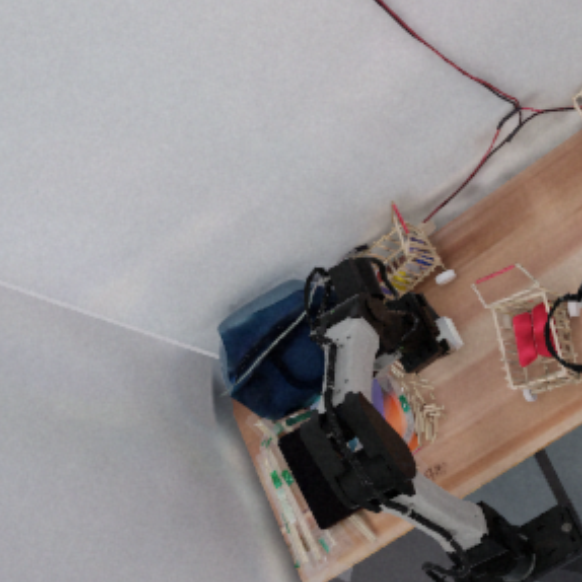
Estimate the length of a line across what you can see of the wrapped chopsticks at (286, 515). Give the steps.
Real span ≈ 21.3 cm
Endpoints: (261, 452), (309, 571)
Span in the image = √((309 - 261)² + (571 - 452)²) = 128 px
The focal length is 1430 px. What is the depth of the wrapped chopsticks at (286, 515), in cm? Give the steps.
Depth = focal length · real span / span in the image = 1430 · 21.3 / 128 = 238.0 cm
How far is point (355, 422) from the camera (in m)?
1.71
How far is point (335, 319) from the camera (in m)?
1.89
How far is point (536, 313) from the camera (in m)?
2.01
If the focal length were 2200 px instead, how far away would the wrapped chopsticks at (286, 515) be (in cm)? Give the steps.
Depth = focal length · real span / span in the image = 2200 · 21.3 / 128 = 366.1 cm
